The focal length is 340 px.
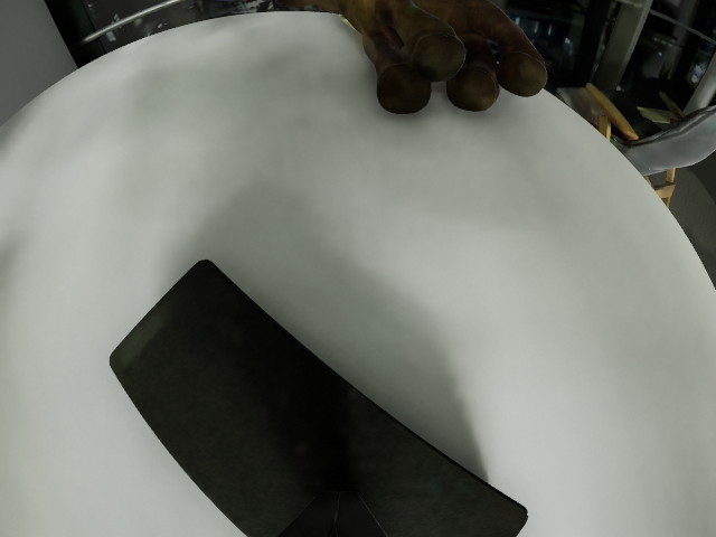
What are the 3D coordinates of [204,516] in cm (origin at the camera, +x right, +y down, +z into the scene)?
(-5.3, 8.6, 8.9)

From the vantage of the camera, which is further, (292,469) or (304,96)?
(304,96)

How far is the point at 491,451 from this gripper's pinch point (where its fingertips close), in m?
0.059

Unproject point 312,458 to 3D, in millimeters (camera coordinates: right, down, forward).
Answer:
(-11, 46, 74)

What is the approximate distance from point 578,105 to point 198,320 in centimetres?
189.0

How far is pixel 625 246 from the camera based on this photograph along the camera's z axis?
135 millimetres

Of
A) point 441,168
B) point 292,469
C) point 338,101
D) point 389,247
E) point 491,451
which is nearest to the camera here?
point 292,469

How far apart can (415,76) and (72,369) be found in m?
0.226

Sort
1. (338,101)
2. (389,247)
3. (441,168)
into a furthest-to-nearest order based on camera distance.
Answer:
(338,101), (441,168), (389,247)

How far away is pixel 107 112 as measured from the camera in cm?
21.7

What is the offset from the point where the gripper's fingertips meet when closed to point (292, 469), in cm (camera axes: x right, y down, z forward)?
(-1.1, -0.7, 0.7)

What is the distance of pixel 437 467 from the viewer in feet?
0.236

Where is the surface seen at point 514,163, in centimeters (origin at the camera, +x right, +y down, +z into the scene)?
(8.2, -5.5, 16.2)

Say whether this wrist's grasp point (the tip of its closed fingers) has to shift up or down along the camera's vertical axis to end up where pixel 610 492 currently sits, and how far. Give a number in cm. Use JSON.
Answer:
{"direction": "down", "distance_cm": 2.8}

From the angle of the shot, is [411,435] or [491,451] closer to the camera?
[411,435]

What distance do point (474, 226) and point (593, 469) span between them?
112 millimetres

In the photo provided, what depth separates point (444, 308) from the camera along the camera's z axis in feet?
0.409

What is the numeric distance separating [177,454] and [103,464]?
6.5 cm

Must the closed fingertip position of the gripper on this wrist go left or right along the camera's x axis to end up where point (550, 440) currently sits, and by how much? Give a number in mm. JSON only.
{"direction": "right", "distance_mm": 73}

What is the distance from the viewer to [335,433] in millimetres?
77

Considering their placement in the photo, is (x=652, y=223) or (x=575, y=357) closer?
(x=575, y=357)

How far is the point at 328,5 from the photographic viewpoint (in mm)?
220

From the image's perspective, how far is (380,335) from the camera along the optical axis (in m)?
0.121

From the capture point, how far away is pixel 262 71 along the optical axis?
0.718ft

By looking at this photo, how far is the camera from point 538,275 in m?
0.130

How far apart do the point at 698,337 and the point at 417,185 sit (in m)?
0.168

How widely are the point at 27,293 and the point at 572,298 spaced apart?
0.934 feet
